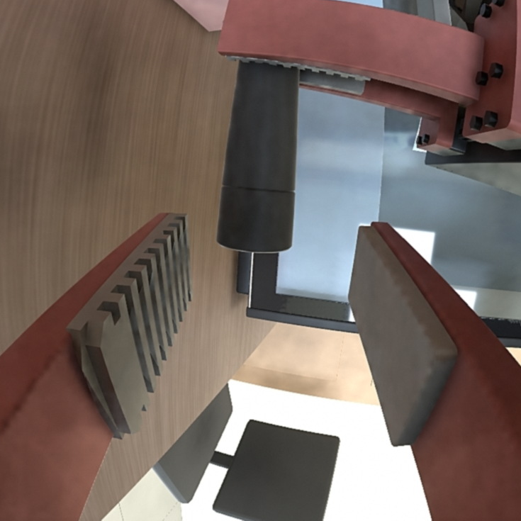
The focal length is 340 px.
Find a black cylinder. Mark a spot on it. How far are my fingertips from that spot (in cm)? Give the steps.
Where the fingertips would meet: pixel (271, 259), depth ≈ 7.2 cm
Black cylinder: pixel (254, 122), depth ≈ 8.7 cm
Forward = object depth - fingertip depth = 8.7 - 7.2 = 1.5 cm
Right of the fingertips ≈ -0.4 cm
Down from the fingertips ≈ -3.7 cm
Total distance = √(forward² + right² + down²) = √(1.5² + (-0.4)² + (-3.7)²) = 4.0 cm
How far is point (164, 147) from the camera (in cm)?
17.2
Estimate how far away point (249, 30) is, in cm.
7.6
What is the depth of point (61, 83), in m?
0.097
